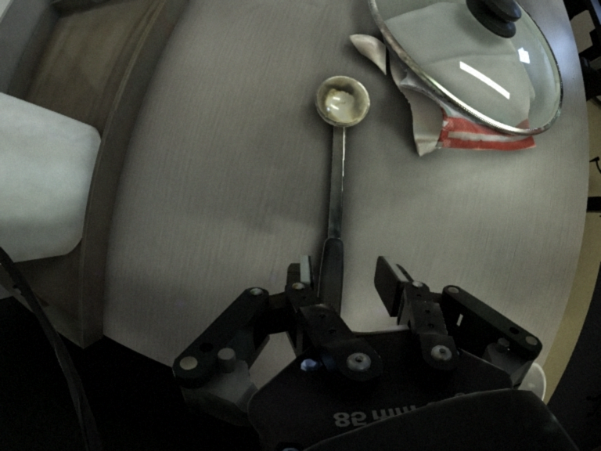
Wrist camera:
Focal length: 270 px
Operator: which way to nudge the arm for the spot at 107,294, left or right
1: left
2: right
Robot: 1
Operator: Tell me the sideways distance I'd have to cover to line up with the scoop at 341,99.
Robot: right 0.3 inches
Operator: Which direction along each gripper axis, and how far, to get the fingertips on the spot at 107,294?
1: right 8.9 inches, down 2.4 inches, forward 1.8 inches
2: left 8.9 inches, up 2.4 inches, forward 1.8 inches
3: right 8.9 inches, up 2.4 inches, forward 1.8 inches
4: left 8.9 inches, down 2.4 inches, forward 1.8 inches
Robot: 4
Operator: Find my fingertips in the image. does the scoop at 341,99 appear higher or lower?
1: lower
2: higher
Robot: 2
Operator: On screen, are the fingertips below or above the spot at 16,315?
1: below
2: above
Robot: 2
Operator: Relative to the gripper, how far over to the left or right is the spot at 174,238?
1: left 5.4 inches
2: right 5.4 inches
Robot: 1
